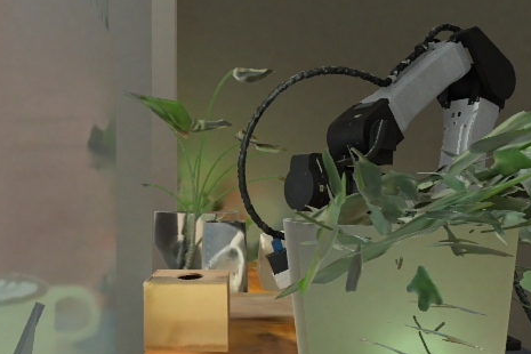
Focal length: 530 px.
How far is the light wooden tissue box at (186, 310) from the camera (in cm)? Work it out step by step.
True span ≈ 11.4 cm
Edges: (144, 310), (229, 310)
Span in pixels = 229 − 144 = 85 px
Distance from the camera = focal length × true span ÷ span in pixels = 530 × 11.4 ÷ 85 = 71.1 cm
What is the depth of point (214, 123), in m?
1.179
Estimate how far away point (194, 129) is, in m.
1.175
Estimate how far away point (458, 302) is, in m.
0.309
